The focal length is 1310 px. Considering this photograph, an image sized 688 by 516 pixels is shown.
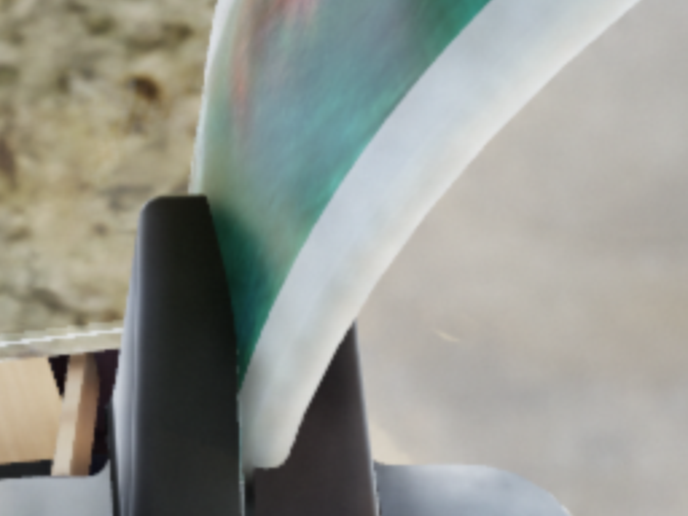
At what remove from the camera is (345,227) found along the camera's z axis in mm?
70

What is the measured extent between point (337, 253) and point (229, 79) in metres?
0.031

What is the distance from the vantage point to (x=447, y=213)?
16.5 cm

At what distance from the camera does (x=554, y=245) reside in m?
0.172

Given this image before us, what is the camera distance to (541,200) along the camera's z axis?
16.9cm

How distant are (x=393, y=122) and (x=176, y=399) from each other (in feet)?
0.074

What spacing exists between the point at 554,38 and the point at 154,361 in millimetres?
34

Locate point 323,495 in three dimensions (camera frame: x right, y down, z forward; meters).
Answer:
(-0.001, 0.013, 0.074)

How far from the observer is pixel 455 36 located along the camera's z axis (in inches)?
2.68

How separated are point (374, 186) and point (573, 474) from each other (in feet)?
0.356

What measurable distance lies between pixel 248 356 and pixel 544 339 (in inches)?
3.93

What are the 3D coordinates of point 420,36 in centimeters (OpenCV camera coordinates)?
(0.4, -1.2, 7.1)

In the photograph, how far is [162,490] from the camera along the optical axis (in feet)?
0.241

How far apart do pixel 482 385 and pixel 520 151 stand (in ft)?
0.099

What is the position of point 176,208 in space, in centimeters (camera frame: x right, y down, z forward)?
(-1.2, -0.4, 9.5)

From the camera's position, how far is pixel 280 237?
7.9 cm

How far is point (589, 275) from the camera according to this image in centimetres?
17.4

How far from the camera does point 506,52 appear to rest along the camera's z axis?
63 millimetres
